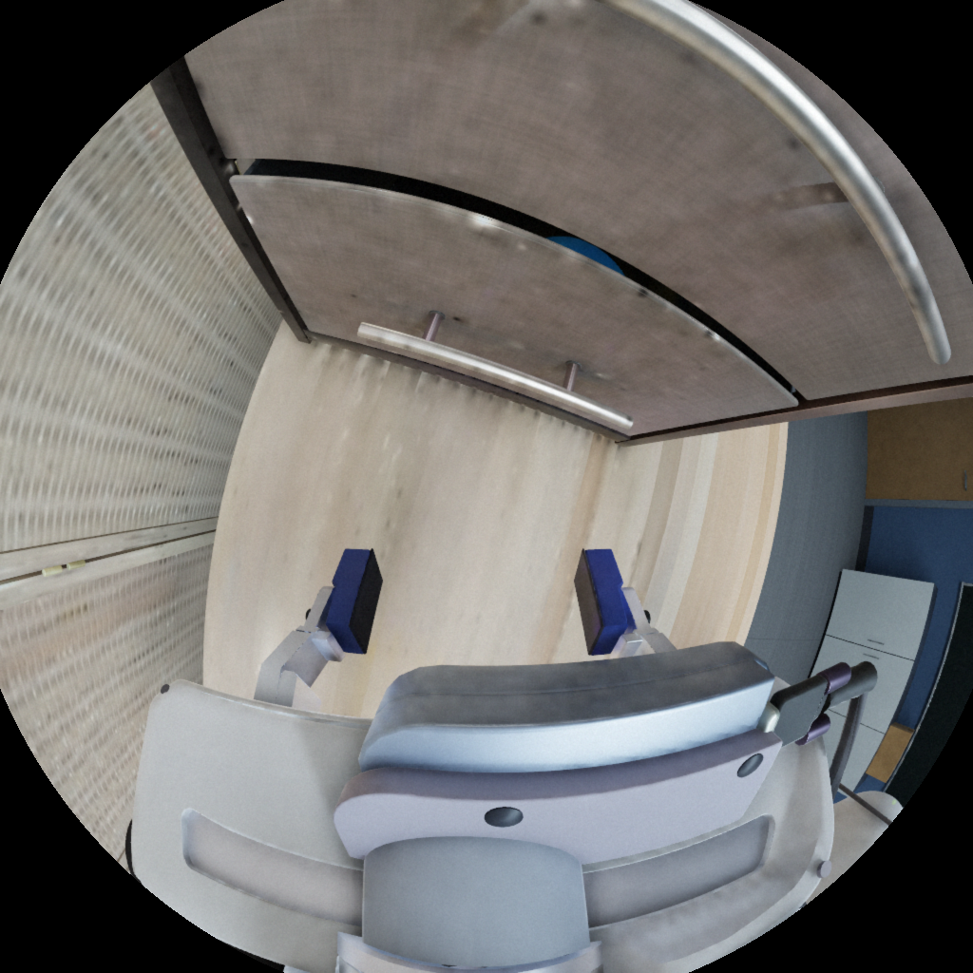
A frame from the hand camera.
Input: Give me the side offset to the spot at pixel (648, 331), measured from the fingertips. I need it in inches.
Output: right: 3 in
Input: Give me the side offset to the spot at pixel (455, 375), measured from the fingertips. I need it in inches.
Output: left: 1 in
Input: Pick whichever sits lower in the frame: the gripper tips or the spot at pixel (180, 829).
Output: the spot at pixel (180, 829)
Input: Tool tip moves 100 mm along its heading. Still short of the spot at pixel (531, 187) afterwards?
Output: no
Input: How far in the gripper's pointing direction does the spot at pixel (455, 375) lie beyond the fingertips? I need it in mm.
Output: 234 mm
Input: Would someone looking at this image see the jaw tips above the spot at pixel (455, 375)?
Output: no
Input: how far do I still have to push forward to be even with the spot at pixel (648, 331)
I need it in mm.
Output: 88 mm
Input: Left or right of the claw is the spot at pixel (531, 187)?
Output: right
